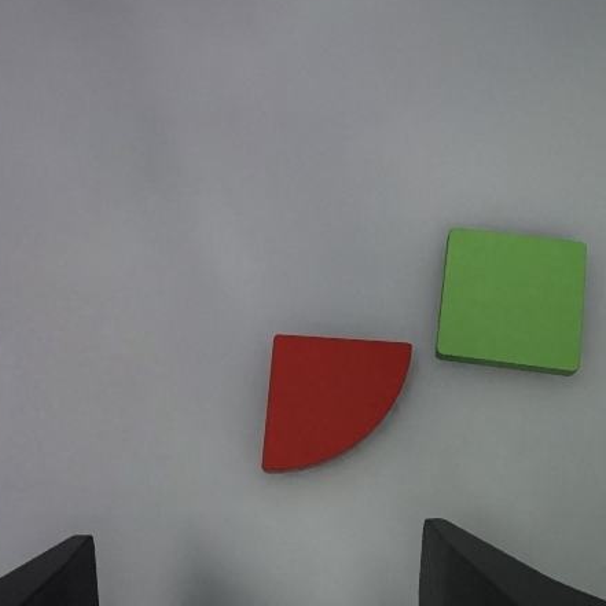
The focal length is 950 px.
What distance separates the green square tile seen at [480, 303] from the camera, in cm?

~17.2 centimetres

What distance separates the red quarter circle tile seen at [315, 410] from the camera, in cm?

~16.7 centimetres

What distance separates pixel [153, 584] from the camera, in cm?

~16.2 centimetres

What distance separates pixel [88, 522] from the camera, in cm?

~16.6 centimetres

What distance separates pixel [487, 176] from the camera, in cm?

~18.6 centimetres

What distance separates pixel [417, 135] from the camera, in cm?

~19.0 centimetres

